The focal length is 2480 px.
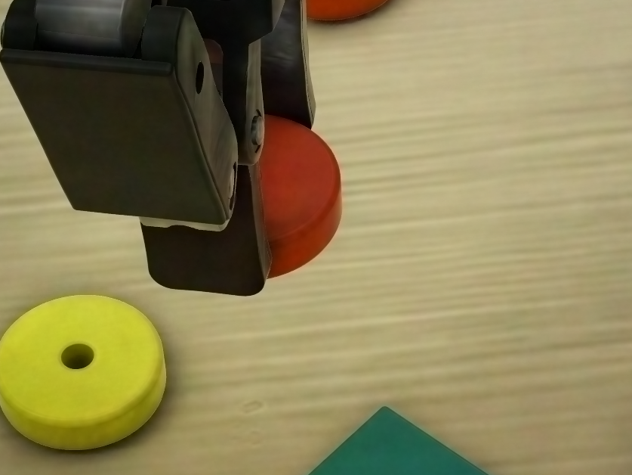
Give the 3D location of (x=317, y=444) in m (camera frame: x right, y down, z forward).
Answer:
(0.000, 0.044, 0.532)

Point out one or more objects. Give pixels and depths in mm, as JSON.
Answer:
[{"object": "yellow disc", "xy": [113, 358], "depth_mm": 537}]

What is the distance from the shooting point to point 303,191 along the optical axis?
46.4 centimetres

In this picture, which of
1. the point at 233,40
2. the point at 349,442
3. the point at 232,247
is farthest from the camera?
the point at 349,442

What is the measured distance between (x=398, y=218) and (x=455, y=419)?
60 mm

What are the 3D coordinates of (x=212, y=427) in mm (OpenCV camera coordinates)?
(-22, 41, 537)

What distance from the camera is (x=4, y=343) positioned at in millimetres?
541

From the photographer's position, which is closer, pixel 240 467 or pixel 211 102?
pixel 211 102

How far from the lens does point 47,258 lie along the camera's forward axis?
1.877ft

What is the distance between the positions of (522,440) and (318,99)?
0.115m

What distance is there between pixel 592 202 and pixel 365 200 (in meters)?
0.053

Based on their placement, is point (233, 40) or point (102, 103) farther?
point (233, 40)

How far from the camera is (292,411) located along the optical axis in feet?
1.768

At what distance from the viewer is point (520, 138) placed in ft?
1.940

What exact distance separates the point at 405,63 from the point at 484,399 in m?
0.107

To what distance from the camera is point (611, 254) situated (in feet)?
1.855

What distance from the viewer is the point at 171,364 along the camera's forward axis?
1.802ft

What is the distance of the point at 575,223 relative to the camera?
1.878 feet
